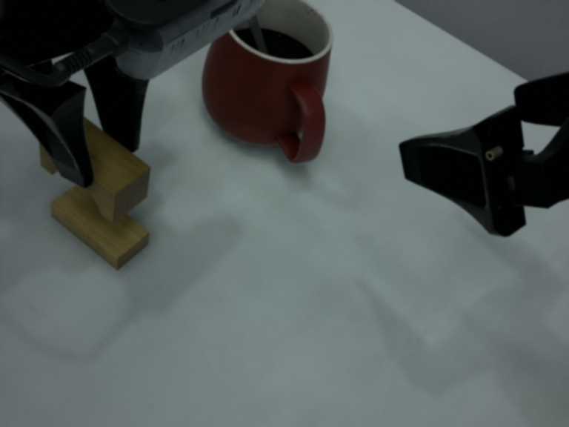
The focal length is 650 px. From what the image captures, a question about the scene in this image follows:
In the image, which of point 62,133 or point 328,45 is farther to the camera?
point 328,45

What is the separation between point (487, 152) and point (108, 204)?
20.5 cm

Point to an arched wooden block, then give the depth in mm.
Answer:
[123, 180], 356 mm

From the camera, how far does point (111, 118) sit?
0.363 meters

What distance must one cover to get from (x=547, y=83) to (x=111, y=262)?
28.0 centimetres

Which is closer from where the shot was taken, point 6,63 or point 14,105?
point 6,63

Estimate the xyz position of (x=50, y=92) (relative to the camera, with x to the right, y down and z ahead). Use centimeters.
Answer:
(-10.7, -5.5, 29.5)

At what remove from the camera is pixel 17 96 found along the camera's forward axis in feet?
0.963

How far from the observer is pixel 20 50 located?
0.275 metres

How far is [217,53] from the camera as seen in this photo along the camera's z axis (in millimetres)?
439

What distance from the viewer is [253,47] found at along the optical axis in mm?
473

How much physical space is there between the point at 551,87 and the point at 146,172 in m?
0.238

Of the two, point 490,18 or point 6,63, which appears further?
point 490,18

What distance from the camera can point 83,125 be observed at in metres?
0.320

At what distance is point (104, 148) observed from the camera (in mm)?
366

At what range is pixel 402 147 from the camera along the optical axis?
0.334m

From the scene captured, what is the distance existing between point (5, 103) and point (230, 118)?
17.0cm

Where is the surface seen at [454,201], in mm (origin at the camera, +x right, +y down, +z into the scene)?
(82, -6, 311)
